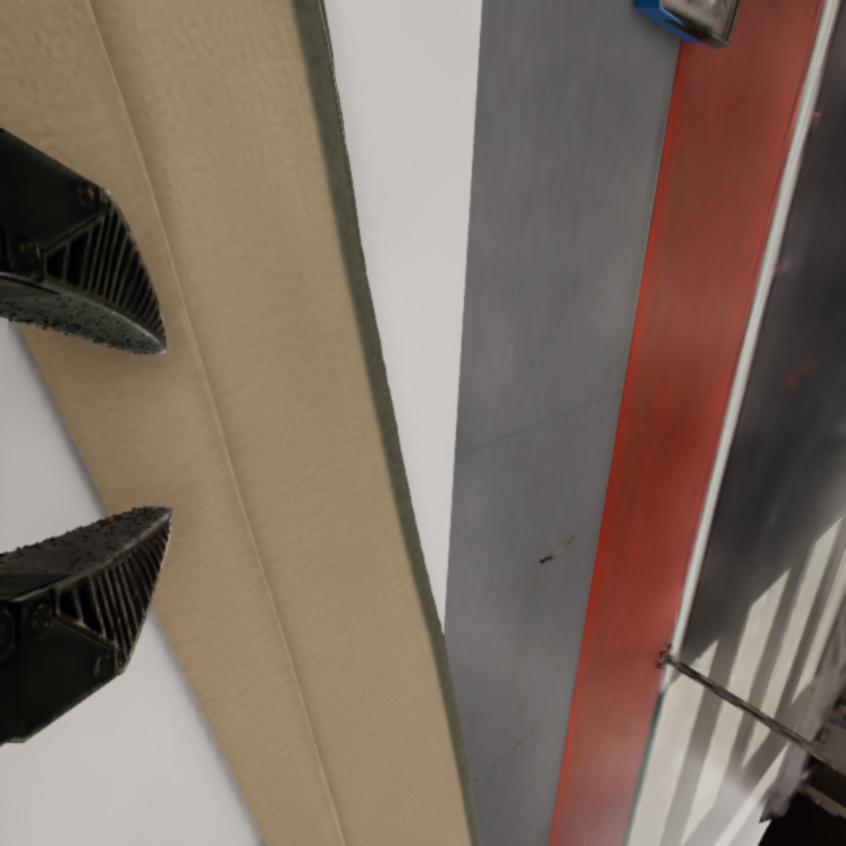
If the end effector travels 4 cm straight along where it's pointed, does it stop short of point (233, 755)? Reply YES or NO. YES
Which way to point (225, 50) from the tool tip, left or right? Easy: right.
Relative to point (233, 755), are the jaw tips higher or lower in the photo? In the photo, the jaw tips appear higher than point (233, 755).
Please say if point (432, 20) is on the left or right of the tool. It's right for point (432, 20).
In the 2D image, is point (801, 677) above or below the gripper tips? Point (801, 677) appears below the gripper tips in the 2D image.
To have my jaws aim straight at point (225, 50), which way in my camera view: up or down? Looks like up.
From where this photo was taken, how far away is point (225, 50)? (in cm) It's roughly 20.6 cm from the lens.
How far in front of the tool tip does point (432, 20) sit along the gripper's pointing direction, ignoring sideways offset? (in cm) Point (432, 20): 6.4 cm.
